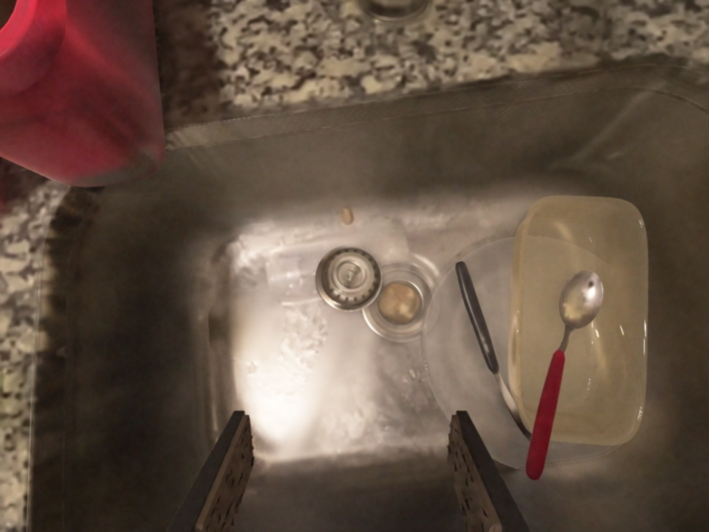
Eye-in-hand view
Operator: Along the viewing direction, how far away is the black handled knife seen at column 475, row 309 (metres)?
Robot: Approximately 0.34 metres.
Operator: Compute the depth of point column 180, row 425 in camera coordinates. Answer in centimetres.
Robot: It's roughly 31 centimetres from the lens.
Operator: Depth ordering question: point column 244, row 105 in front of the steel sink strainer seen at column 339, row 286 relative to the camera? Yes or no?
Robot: Yes.
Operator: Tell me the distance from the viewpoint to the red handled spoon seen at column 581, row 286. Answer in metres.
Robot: The camera is 0.35 metres from the red handled spoon seen at column 581, row 286.
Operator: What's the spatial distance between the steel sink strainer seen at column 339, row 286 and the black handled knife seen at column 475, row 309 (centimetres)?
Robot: Roughly 14 centimetres in a straight line.
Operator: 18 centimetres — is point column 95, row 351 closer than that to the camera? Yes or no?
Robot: No.
